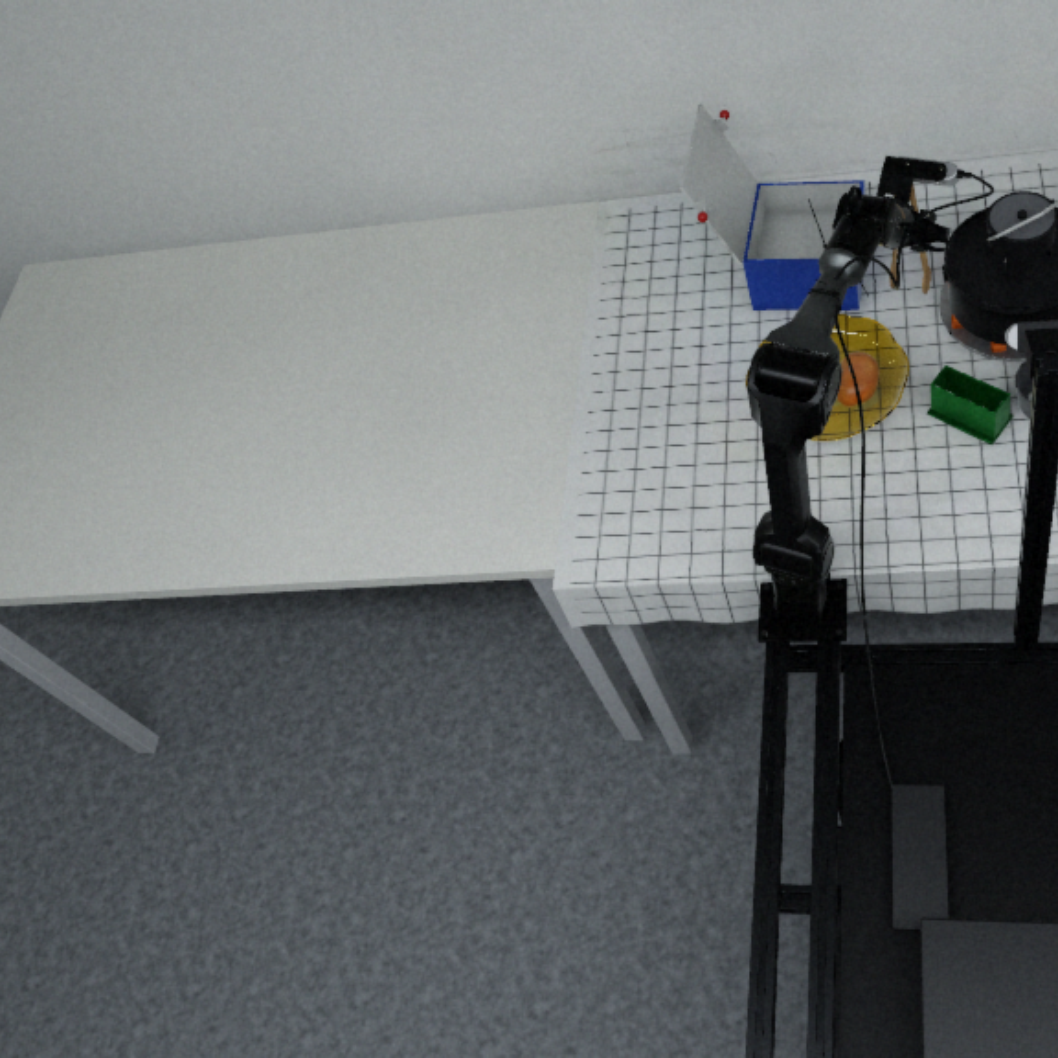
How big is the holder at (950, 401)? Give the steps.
Real size ≈ 13.1 cm
Edges: (929, 384), (1008, 423)
Size in the image = √((1008 - 929)² + (423 - 384)²) = 88 px
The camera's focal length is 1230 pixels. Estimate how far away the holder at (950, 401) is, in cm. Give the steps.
Depth = focal length · real size / size in the image = 1230 · 13.1 / 88 = 183.1 cm
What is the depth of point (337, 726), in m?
2.645
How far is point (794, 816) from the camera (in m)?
2.347
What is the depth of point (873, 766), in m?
1.625
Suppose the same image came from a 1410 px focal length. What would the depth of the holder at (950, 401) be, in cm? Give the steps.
Depth = focal length · real size / size in the image = 1410 · 13.1 / 88 = 209.9 cm
